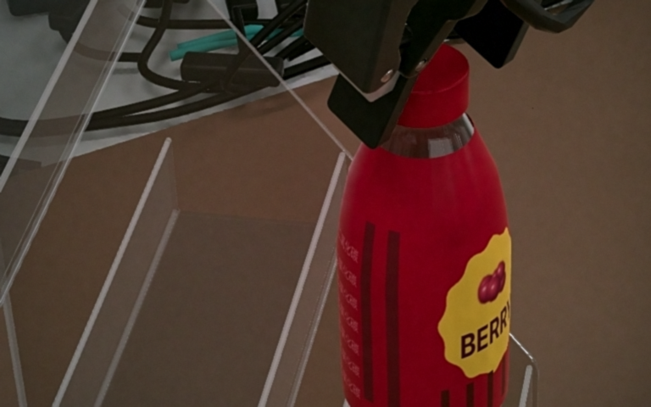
**Check whether the distance from the camera to the spot at column 456, row 354 is below 200 cm.**
yes

**Along the viewing direction, how far away is the spot at column 419, row 111 in cm?**
Roughly 73.5 cm.

**does the camera sit more than 47 cm from the spot at column 370, row 54**
yes

**Camera-to-spot at column 562, row 108 range in cm?**
Maybe 108.7 cm.

**Where along the depth axis is the spot at column 550, row 303, counting from the camera in cm?**
Looks like 97.5 cm.

**What depth does the camera see the spot at column 405, row 322 at in cm?**
76.8 cm, roughly.

**Give an estimate of the distance between the spot at column 370, row 54 and the spot at column 405, row 322. (in cm)**
Straight line: 14.0 cm.

